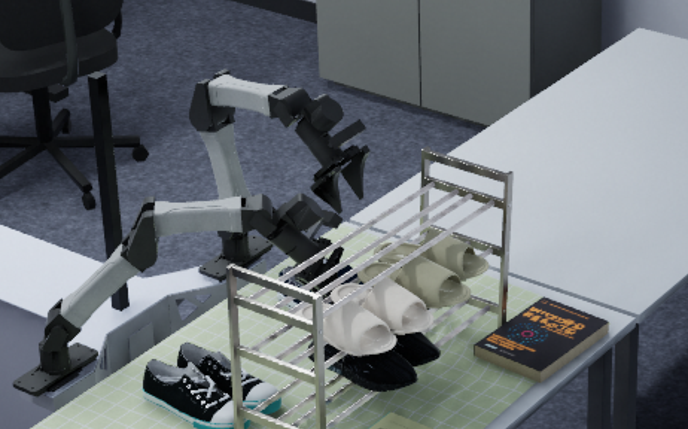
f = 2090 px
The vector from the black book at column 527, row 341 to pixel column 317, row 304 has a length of 0.69m.
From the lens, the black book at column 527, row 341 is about 4.48m away.
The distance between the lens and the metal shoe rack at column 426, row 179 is 4.53m.
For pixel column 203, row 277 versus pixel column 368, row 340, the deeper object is pixel column 203, row 277.
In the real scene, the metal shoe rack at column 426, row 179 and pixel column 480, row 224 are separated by 0.53m, point to point.
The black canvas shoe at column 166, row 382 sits 4.41m from the camera.
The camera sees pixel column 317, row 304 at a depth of 3.97m.
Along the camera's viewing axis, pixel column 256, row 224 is 4.29m out.
